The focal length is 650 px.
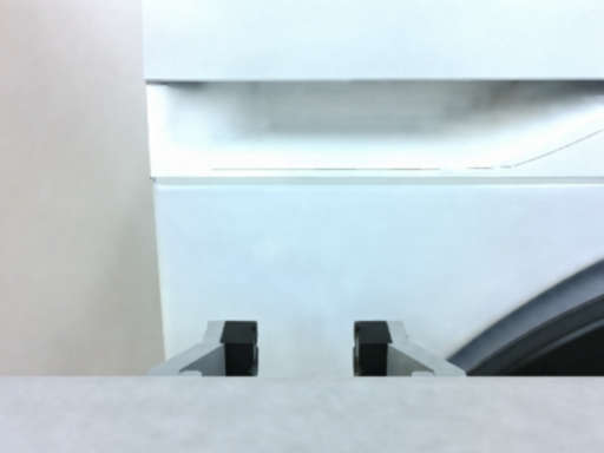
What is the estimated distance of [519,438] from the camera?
12.6cm

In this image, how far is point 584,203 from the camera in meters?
0.258

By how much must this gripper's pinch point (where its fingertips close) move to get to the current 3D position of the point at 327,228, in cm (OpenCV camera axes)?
(0.9, -3.4, 6.0)

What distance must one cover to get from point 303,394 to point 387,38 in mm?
153

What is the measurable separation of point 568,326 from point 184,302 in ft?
0.501

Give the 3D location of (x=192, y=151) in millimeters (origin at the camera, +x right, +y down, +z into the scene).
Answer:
(-44, -30, 263)

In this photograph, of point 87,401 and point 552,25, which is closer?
point 87,401

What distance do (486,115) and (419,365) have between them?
149mm

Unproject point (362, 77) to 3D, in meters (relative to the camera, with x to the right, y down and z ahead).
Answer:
(0.023, -0.057, 0.247)

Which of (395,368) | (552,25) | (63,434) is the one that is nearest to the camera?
(63,434)

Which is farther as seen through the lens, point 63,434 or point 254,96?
point 254,96

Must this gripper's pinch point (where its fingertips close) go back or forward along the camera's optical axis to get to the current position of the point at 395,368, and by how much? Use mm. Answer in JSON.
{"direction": "back", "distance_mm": 23}

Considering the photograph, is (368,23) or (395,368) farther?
(368,23)

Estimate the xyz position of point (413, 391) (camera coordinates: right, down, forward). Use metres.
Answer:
(0.024, 0.036, 0.141)

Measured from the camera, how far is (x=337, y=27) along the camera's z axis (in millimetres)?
244

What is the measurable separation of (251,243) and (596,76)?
0.485ft

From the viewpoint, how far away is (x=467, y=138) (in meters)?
0.273

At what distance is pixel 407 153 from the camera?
0.267m

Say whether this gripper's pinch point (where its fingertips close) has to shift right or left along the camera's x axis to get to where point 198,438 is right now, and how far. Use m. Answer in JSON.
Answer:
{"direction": "left", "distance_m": 0.021}

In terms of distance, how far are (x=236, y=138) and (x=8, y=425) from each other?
171mm

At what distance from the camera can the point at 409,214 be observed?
0.260 metres

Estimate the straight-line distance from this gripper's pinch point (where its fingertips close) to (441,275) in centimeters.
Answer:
8.5

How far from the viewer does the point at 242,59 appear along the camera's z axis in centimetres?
24.7

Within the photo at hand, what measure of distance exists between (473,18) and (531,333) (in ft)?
0.402

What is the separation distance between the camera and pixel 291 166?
0.258 metres

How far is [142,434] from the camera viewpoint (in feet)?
0.417

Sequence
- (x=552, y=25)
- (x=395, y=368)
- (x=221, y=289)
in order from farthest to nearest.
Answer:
(x=221, y=289) > (x=552, y=25) > (x=395, y=368)
